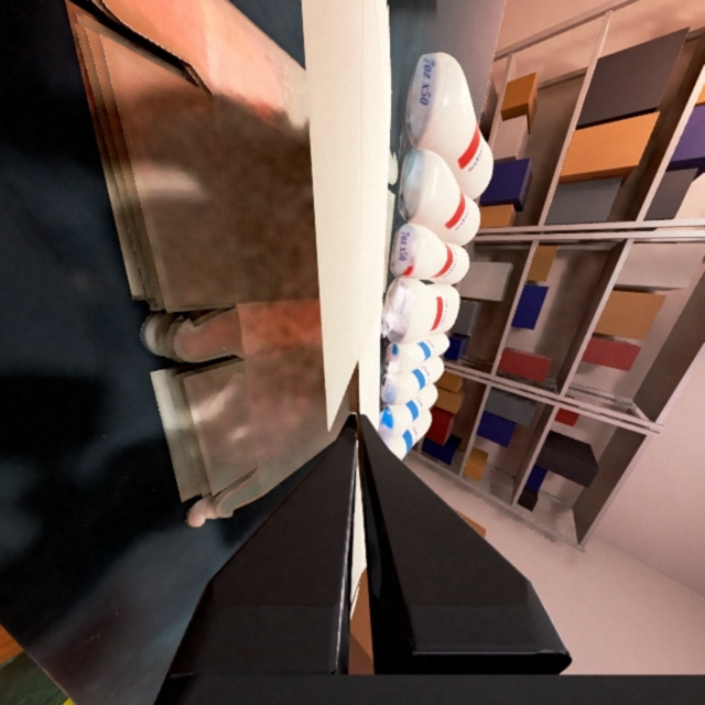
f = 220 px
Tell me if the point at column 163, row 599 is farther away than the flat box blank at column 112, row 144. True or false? True.
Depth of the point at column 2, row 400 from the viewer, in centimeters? Approx. 12.5 centimeters.
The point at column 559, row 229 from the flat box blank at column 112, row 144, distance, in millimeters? Approx. 1985 millimeters.
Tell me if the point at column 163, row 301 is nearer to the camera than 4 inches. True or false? False.
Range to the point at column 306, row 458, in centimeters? Approx. 33.3 centimeters.
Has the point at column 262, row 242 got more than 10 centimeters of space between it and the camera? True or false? True.
